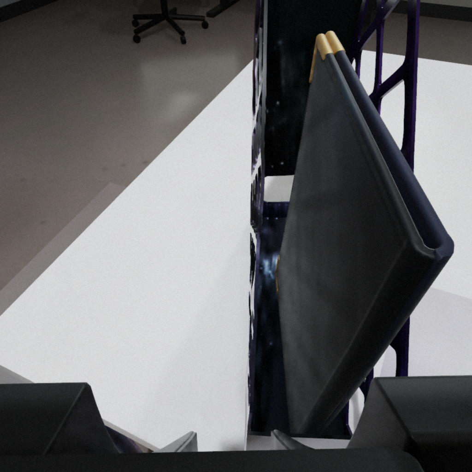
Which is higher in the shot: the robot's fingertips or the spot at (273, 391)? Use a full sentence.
The spot at (273, 391) is higher in the shot.
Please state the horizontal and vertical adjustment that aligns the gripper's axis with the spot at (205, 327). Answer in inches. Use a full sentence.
In the end effector's frame, pointing the fingers straight at the spot at (205, 327) calls for a shift of 0.9 in left and 2.3 in down.
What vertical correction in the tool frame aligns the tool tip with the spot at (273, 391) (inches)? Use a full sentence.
The up/down move of the end effector in its own frame that lines it up with the spot at (273, 391) is 3.2 in down.
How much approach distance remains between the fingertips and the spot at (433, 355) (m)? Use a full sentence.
The gripper's remaining advance to be level with the spot at (433, 355) is 0.132 m.
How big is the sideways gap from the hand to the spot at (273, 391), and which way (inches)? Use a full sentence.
The side-to-side move that centers the gripper on the spot at (273, 391) is 1.2 in right.
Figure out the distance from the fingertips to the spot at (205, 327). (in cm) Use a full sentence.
The separation between the fingertips and the spot at (205, 327) measures 17.2 cm.
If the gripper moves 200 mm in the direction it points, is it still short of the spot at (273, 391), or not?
no
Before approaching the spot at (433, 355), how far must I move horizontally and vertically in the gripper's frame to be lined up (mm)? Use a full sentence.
In the gripper frame, pointing the fingers straight at the spot at (433, 355) calls for a shift of 165 mm right and 68 mm down.
